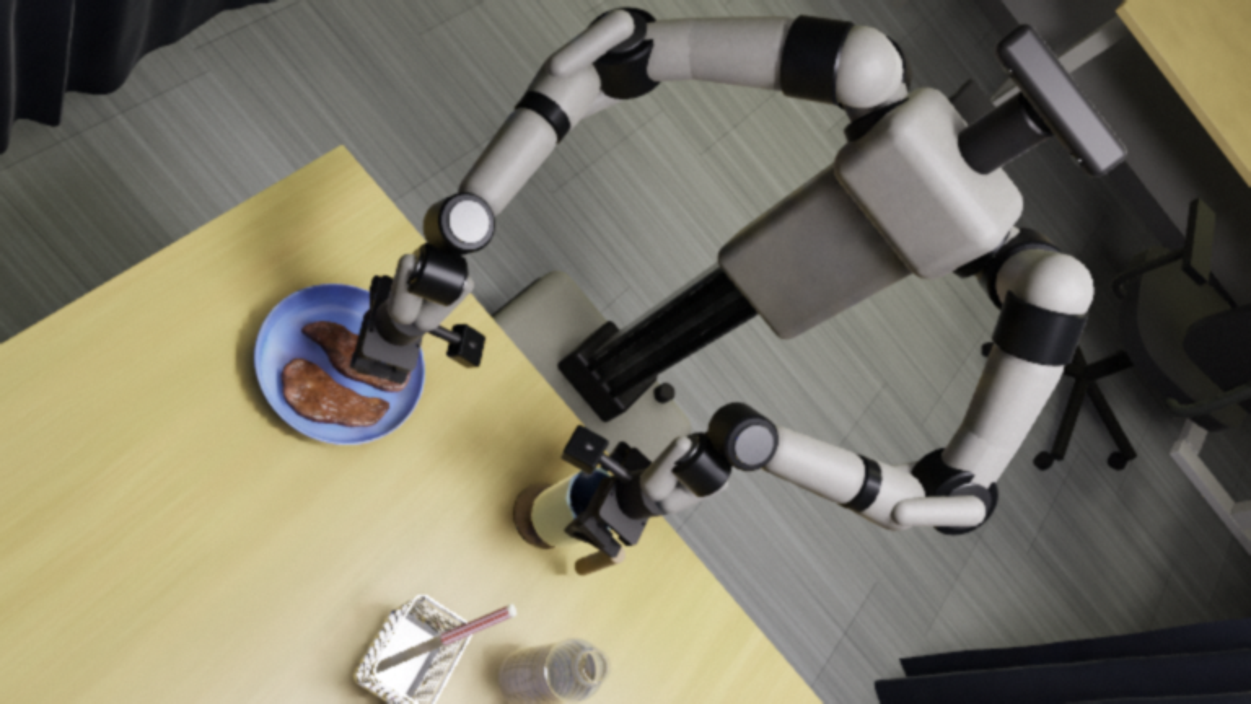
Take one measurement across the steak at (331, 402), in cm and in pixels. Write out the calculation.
True size: about 12.7 cm
Endpoints: (280, 375), (374, 425)
Size in the image = sqrt((374 - 280)^2 + (425 - 375)^2) = 106 px
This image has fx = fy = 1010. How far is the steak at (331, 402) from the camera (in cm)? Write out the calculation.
Distance = focal length * true size / size in the image = 1010 * 12.7 / 106 = 121.0 cm
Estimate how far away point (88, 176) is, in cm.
192.2
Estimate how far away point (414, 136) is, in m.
2.325
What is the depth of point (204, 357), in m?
1.198
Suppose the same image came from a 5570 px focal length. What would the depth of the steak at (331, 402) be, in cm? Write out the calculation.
Distance = focal length * true size / size in the image = 5570 * 12.7 / 106 = 667.3 cm
